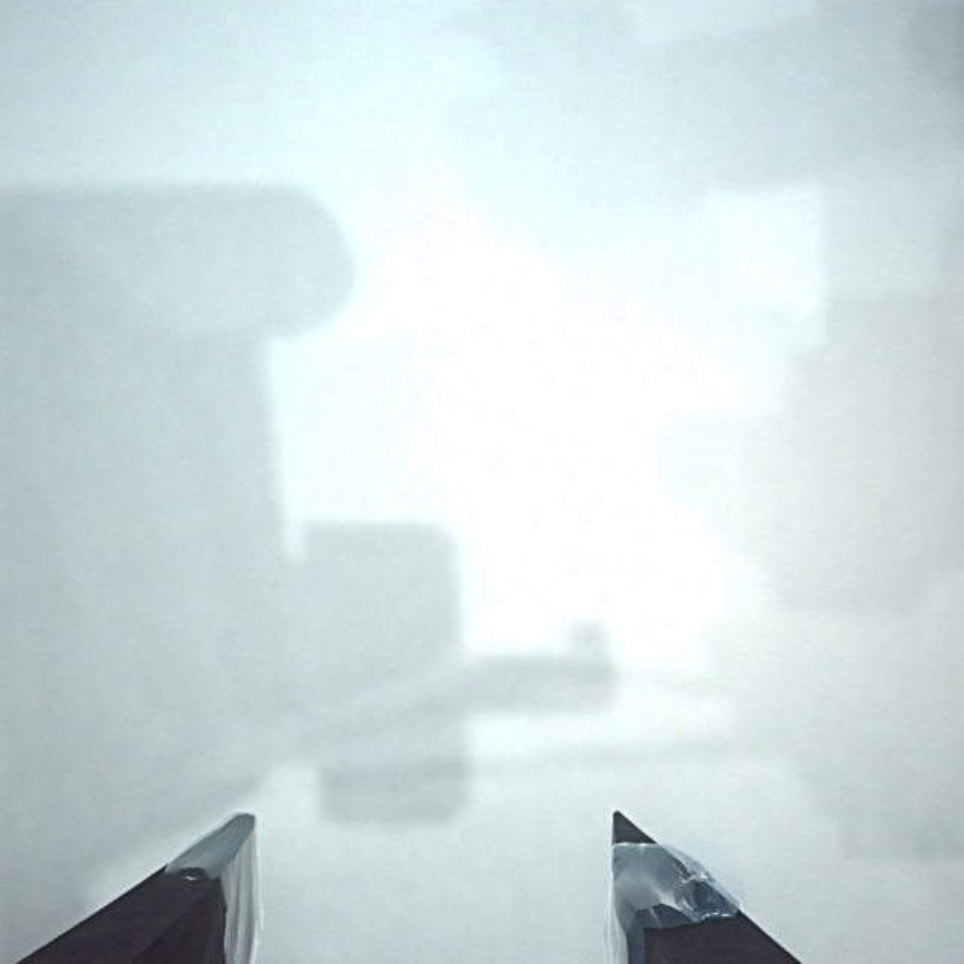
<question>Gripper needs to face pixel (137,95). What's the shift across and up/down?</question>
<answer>Needs 7.1 cm left and 10.3 cm up to point at pixel (137,95).</answer>
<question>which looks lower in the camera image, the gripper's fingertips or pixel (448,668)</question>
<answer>The gripper's fingertips are lower in the camera image.</answer>
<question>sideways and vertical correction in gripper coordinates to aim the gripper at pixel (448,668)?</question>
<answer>The alignment correction needed for pixel (448,668) in the tool frame is 0.2 cm left and 2.1 cm down.</answer>
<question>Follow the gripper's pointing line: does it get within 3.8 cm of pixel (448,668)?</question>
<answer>yes</answer>
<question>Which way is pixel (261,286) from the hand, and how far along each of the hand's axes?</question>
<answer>Go 4.4 cm left, 6.2 cm up and 11.8 cm forward.</answer>
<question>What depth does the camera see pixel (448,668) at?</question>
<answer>Pixel (448,668) sits about 18.6 cm away.</answer>
